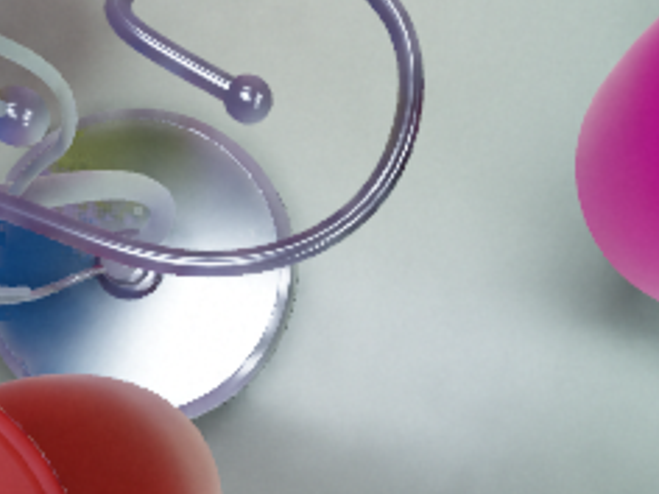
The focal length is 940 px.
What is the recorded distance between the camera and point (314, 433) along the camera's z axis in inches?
16.89

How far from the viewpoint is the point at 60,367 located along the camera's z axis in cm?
42.1

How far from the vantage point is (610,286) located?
16.99 inches

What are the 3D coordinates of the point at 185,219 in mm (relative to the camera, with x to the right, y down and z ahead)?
(-64, -12, 428)

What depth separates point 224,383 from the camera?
41.6 cm

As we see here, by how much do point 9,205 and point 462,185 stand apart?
1.084ft

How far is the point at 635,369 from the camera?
0.42m

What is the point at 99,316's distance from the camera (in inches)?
16.69

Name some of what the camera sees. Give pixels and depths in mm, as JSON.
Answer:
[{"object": "silver metal wine glass rack", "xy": [196, 224], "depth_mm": 427}]

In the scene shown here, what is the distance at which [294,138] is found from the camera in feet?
1.48

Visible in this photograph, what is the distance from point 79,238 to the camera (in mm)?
128

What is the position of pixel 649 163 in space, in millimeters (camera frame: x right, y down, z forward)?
(67, -17, 199)
